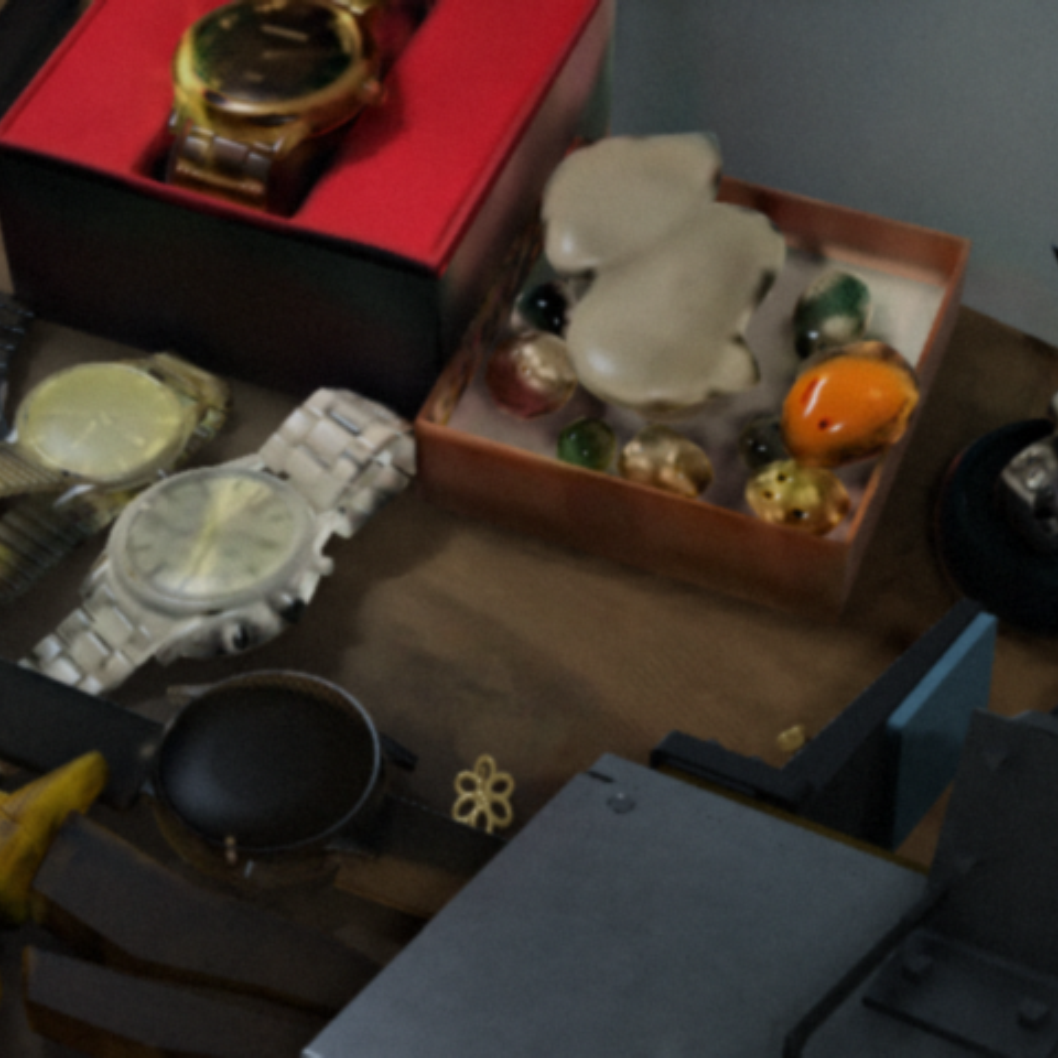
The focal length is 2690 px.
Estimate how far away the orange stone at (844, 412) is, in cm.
57.0
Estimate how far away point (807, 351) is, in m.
0.570
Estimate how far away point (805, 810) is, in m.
0.432
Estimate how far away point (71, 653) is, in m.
0.533
